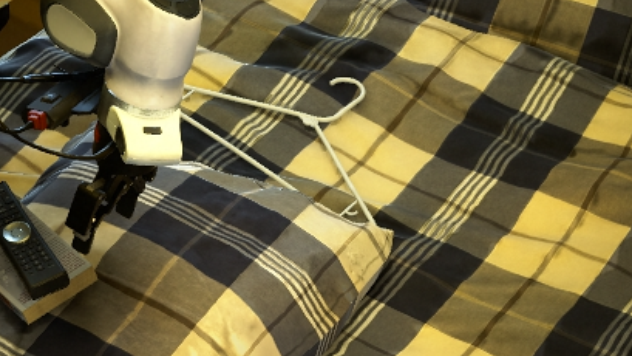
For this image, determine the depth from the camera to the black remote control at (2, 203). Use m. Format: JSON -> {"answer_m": 2.59}
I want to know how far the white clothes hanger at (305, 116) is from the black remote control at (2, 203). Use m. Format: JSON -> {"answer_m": 0.57}
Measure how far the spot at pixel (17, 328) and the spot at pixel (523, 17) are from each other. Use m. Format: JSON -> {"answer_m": 1.02}
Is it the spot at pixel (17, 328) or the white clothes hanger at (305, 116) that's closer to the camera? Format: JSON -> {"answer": "spot at pixel (17, 328)"}
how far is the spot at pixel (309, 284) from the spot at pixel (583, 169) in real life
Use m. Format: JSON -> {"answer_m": 0.51}
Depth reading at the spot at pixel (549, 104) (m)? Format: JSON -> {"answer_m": 3.07}
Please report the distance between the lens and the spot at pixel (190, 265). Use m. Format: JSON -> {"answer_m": 2.59}
